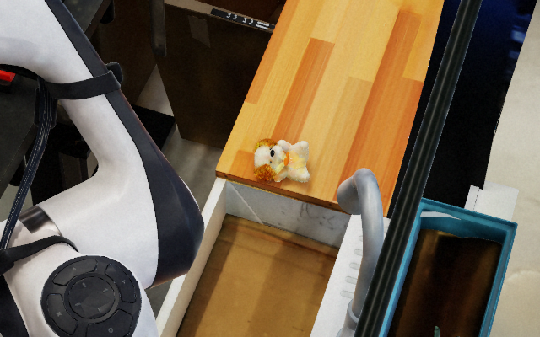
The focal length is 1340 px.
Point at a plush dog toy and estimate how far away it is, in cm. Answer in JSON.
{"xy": [290, 163], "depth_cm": 147.9}
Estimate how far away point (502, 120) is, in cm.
230.6
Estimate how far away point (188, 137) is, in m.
2.237
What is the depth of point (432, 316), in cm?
123.8
